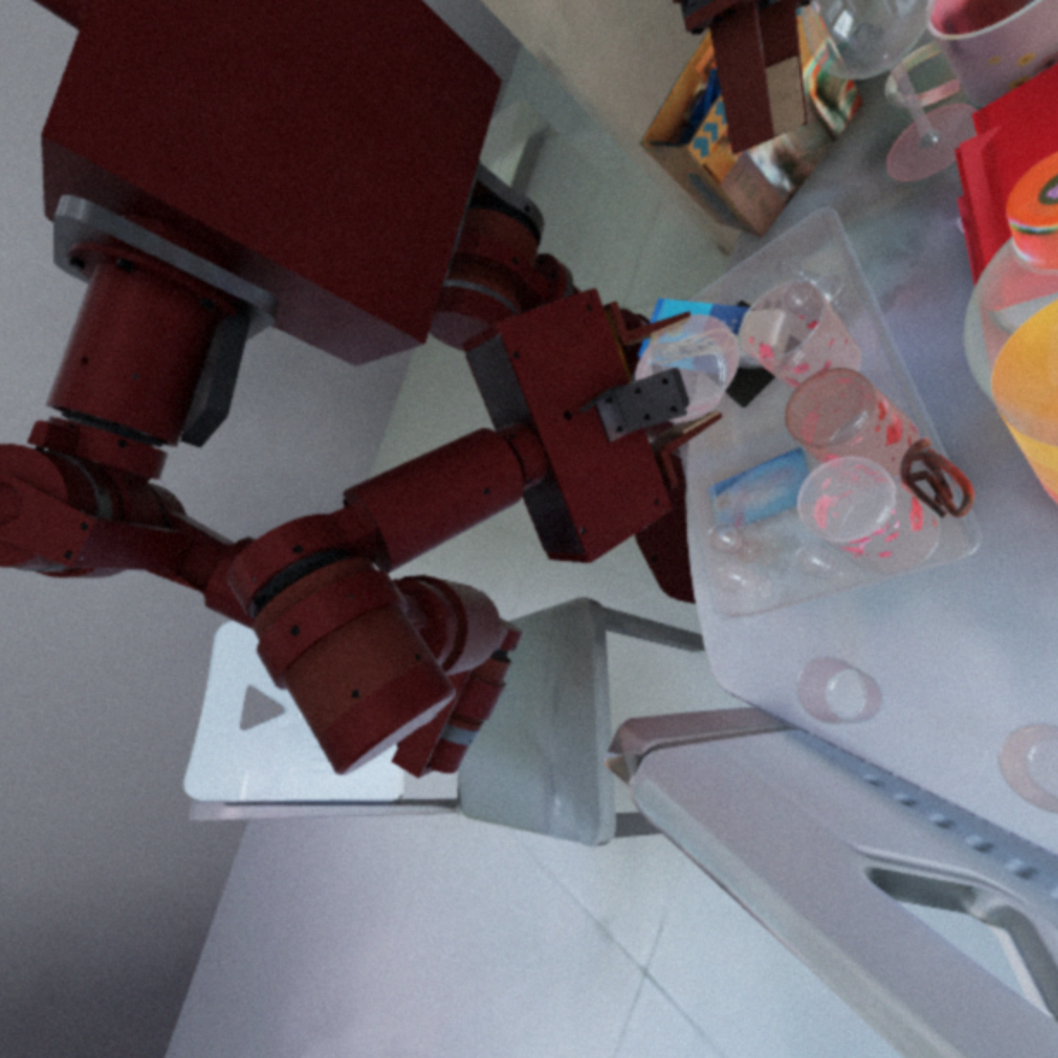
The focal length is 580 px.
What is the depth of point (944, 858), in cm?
34.7
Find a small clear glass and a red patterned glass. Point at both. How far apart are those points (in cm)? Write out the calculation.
Small clear glass: at (1057, 758), depth ≈ 34.4 cm
Red patterned glass: at (874, 515), depth ≈ 37.4 cm
Gap across the image ≈ 17.0 cm
Depth gap = 37.4 − 34.4 = 3.0 cm
Distance = √(gap across the image² + depth gap²) = √(17.0² + 3.0²) = 17.3 cm
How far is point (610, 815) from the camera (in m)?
0.971
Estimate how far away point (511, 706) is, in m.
1.183
